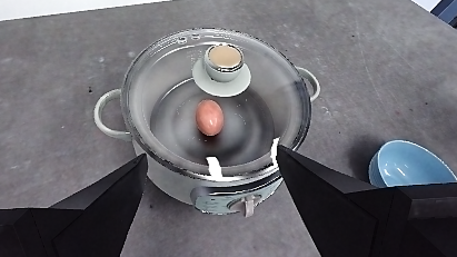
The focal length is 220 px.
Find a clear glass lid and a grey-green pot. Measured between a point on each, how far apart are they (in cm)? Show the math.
Clear glass lid: pixel (199, 78), depth ≈ 25.2 cm
Grey-green pot: pixel (249, 188), depth ≈ 23.0 cm
Difference in the image plane ≈ 12.9 cm
Depth difference = 25.2 − 23.0 = 2.2 cm
Straight-line distance = √(difference in the image plane² + depth difference²) = √(12.9² + 2.2²) = 13.1 cm
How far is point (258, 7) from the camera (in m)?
0.66
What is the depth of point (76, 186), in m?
0.33
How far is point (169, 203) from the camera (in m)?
0.33
